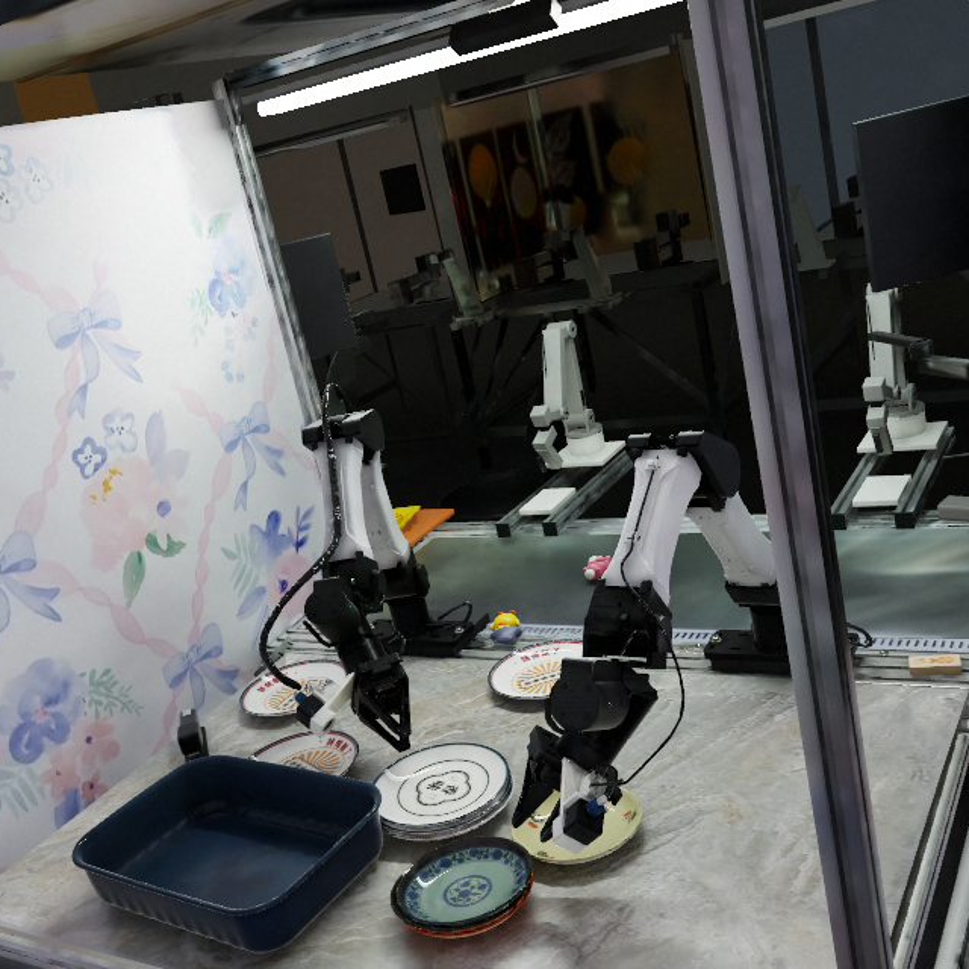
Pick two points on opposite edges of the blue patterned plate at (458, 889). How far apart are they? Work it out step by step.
Physical span ~ 15.1 cm
Edges: (398, 903), (532, 859)
Span in the image = sqrt((532 - 398)**2 + (903 - 859)**2) = 141 px
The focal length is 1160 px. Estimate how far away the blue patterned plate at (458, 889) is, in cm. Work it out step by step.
Distance from the camera = focal length * physical span / span in the image = 1160 * 15.1 / 141 = 124.2 cm
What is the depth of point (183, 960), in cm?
128.3
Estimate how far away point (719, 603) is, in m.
1.830
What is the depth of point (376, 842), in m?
1.360
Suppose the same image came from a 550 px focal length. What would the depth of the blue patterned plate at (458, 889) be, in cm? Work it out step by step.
Distance from the camera = focal length * physical span / span in the image = 550 * 15.1 / 141 = 58.9 cm
